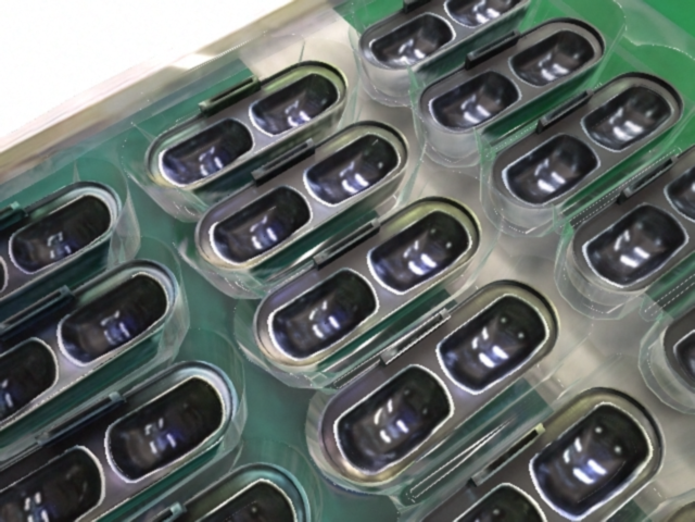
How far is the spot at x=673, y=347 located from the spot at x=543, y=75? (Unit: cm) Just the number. 10
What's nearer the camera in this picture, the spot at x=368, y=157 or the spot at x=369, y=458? spot at x=369, y=458
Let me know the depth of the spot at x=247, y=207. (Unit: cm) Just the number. 17
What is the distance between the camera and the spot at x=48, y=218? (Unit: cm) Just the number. 17
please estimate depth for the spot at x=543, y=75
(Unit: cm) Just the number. 20
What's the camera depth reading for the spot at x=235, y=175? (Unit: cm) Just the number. 18
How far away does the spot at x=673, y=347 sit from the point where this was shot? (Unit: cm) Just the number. 15
